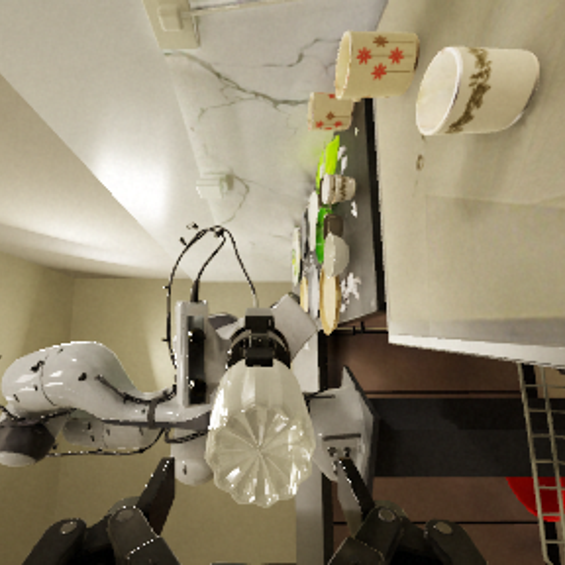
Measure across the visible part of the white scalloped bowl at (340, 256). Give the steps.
True span: about 9.3 cm
Opposite edges: (336, 235), (336, 274)
Span in pixels = 274 - 235 = 39 px
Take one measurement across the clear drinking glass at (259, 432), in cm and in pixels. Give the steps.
True span: about 6.2 cm
Opposite edges: (209, 425), (315, 440)
Span in pixels = sqrt((315 - 209)^2 + (440 - 425)^2) = 107 px
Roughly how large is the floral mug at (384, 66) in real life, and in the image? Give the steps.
True span: about 12.6 cm
Opposite edges: (335, 66), (417, 66)
Span in pixels = 417 - 335 = 82 px
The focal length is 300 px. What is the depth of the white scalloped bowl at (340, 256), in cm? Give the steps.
Distance from the camera = focal length * true span / span in pixels = 300 * 9.3 / 39 = 71.5 cm
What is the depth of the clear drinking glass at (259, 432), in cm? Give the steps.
Distance from the camera = focal length * true span / span in pixels = 300 * 6.2 / 107 = 17.4 cm
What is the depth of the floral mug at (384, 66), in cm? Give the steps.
Distance from the camera = focal length * true span / span in pixels = 300 * 12.6 / 82 = 46.1 cm
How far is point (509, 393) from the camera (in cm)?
117.7
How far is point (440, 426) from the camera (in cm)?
62.9
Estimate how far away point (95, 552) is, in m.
0.108
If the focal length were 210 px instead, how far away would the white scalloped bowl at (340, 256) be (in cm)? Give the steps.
Distance from the camera = focal length * true span / span in pixels = 210 * 9.3 / 39 = 50.1 cm
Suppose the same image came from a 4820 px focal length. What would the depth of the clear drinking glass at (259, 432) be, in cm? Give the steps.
Distance from the camera = focal length * true span / span in pixels = 4820 * 6.2 / 107 = 279.3 cm
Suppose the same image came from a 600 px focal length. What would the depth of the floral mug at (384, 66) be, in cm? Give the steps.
Distance from the camera = focal length * true span / span in pixels = 600 * 12.6 / 82 = 92.2 cm
